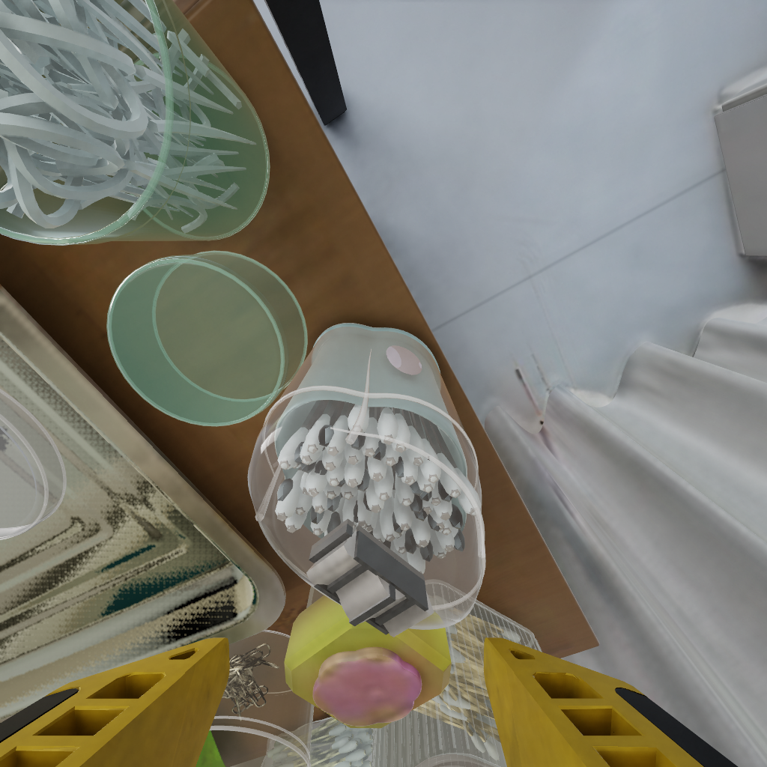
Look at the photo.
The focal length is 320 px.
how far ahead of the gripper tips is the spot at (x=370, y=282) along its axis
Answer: 0.038 m.
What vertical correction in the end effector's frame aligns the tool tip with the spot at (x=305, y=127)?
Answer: Up by 0.170 m.
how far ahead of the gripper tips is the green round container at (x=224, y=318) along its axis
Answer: 0.013 m.
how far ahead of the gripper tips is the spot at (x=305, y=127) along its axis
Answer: 0.022 m.
